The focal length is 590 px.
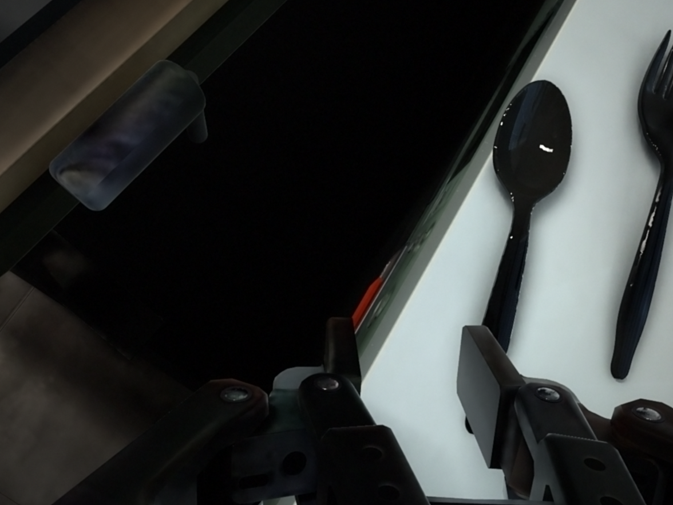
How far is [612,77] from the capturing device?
0.831ft

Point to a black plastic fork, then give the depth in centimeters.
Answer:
(668, 133), 24.4 centimeters

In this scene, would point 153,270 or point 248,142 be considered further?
point 248,142

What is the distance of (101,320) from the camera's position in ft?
2.927

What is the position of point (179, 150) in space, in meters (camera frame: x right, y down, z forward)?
(-0.294, -0.191, 1.104)

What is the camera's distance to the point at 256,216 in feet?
3.595

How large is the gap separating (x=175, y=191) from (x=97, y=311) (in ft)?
0.939

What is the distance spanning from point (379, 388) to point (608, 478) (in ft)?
0.395

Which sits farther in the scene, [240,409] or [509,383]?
[509,383]

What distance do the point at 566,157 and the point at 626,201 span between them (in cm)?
3.3

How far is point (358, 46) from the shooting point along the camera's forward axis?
3.981ft

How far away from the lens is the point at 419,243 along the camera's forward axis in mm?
322

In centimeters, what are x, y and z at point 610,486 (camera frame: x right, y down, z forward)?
(4.1, 3.5, 8.9)

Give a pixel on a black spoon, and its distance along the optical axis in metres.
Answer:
(538, 131), 0.239 metres

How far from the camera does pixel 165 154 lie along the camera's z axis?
1.098 metres

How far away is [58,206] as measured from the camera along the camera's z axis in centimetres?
39.0

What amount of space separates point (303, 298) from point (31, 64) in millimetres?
758

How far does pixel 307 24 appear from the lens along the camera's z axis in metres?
1.208

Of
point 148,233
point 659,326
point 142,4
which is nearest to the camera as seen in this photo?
point 659,326
